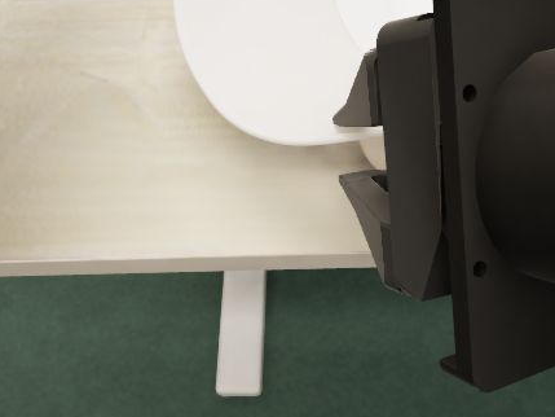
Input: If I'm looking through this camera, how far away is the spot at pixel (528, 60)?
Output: 14.7 centimeters.
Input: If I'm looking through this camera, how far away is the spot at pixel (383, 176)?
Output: 23.6 centimeters.
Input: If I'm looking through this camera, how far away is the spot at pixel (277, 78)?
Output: 26.9 centimeters.
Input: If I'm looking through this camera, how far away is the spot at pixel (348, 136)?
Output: 22.8 centimeters.
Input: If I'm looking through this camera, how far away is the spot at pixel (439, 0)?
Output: 14.0 centimeters.
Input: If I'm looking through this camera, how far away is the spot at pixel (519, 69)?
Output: 14.6 centimeters.
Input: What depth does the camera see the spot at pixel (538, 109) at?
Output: 13.1 centimeters.
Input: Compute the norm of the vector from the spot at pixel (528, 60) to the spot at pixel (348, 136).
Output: 8.8 centimeters.
